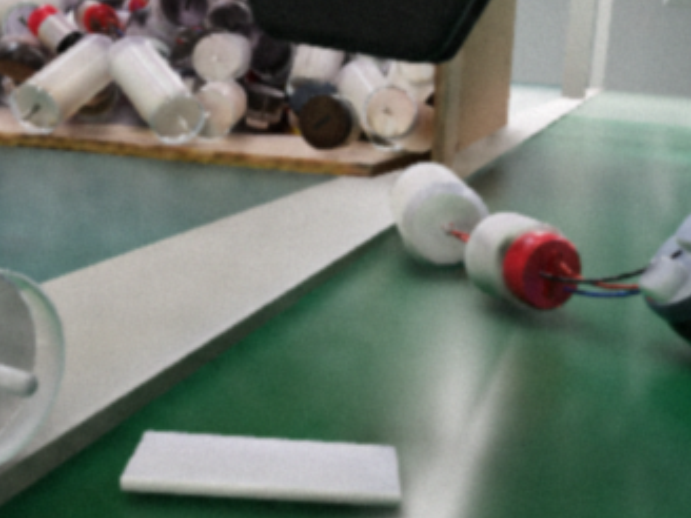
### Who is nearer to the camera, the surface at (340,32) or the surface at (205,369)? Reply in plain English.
Comparing the surface at (340,32) and the surface at (205,369), the smaller distance from the camera belongs to the surface at (340,32).

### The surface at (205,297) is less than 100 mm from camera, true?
no

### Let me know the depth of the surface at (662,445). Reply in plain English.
Measured from the camera, the surface at (662,445) is 152 mm away.

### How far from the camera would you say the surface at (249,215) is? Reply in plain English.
Along the camera's viewing axis, the surface at (249,215) is 305 mm out.

